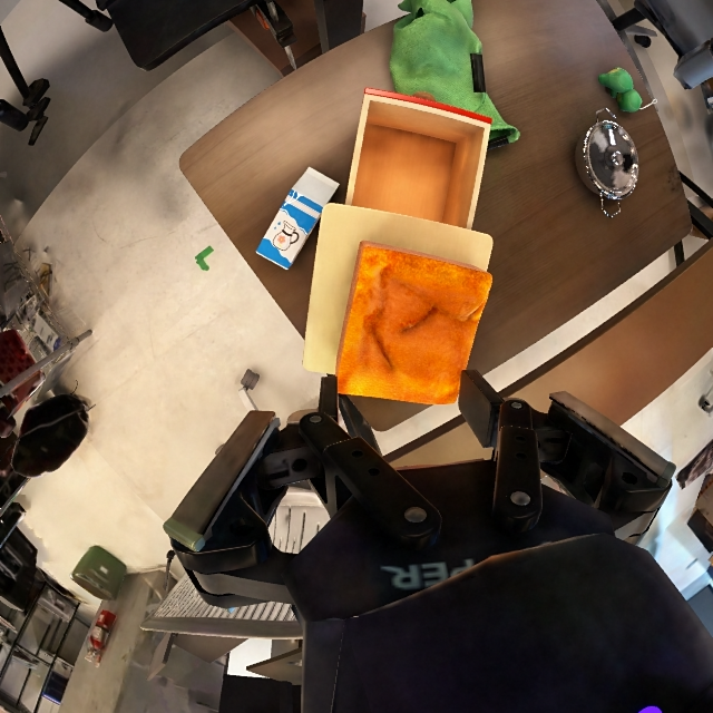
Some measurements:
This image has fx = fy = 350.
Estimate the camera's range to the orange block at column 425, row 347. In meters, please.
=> ~0.246 meters
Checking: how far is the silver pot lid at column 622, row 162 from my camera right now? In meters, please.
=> ~0.297 meters
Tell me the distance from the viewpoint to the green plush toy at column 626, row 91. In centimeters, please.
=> ~26.9 centimeters
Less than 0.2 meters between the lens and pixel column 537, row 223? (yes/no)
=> no
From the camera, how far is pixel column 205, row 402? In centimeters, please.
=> ~126.6 centimeters
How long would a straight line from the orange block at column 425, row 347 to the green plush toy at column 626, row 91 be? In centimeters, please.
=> ~45.9 centimeters
